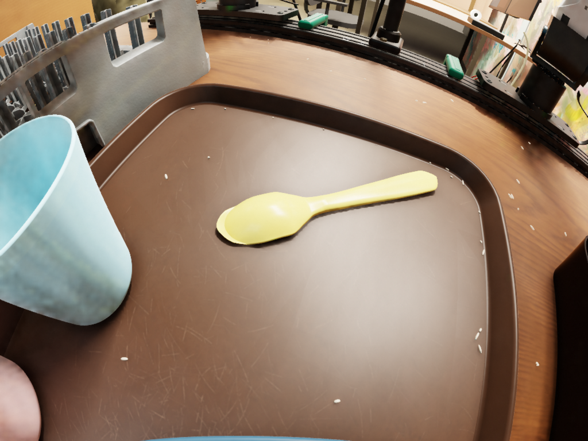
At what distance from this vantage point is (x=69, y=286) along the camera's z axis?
7.5 cm

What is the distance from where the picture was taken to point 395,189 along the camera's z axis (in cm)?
17.7

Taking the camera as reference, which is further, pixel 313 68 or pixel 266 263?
pixel 313 68

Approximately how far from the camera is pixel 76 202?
70 millimetres

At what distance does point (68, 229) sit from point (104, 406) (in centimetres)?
9.2

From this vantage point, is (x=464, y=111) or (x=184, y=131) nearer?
(x=184, y=131)

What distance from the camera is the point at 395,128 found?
0.20 m

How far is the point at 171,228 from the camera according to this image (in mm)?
150

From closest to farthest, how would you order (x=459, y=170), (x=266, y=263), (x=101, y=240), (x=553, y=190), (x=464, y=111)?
(x=101, y=240), (x=266, y=263), (x=459, y=170), (x=553, y=190), (x=464, y=111)

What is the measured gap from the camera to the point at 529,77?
250 millimetres

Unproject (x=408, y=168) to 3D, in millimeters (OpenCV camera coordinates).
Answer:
(89, -40, 198)

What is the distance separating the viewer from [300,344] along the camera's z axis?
0.12 metres

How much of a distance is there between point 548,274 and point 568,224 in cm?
10.7

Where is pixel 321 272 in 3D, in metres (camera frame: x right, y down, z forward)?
(0.015, 0.028, 0.143)

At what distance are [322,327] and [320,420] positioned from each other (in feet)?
0.15

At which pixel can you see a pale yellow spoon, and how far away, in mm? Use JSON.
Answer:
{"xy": [249, 215], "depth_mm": 148}

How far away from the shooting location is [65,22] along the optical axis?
0.21m

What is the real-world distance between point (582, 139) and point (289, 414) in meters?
1.38
